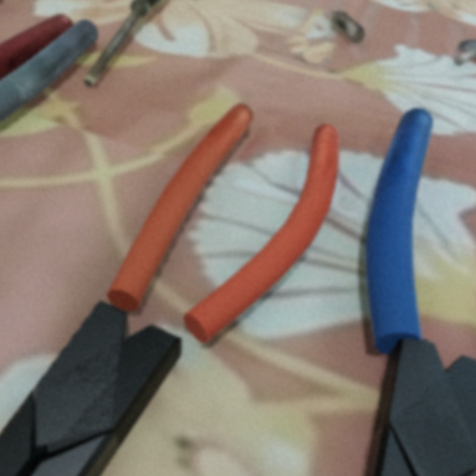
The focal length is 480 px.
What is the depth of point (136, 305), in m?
0.106
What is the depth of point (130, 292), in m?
0.103
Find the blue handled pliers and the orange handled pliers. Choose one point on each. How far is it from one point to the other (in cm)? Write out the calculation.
Blue handled pliers: pixel (439, 426), depth ≈ 8.7 cm
Orange handled pliers: pixel (74, 402), depth ≈ 8.6 cm
Offset across the image ≈ 6.6 cm
Depth offset = 8.7 - 8.6 = 0.1 cm
Total distance = √(offset across the image² + depth offset²) = √(6.6² + 0.1²) = 6.6 cm
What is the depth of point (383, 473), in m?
0.081
